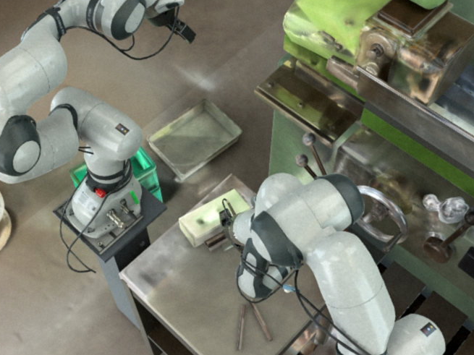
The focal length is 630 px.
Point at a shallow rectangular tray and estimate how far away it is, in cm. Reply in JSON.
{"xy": [206, 137], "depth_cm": 291.9}
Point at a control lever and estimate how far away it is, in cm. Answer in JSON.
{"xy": [438, 249], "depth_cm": 174.8}
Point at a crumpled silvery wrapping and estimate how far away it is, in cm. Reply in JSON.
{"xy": [449, 211], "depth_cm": 165.5}
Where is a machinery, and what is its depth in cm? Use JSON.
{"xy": [423, 65], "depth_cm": 155.8}
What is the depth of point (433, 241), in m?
1.761
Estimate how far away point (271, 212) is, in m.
1.139
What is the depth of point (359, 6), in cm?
172.0
